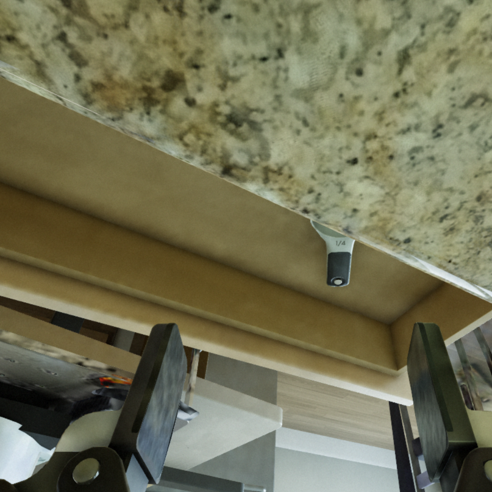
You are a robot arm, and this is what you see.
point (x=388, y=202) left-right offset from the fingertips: right by 0.047m
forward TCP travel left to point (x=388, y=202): 0.111m
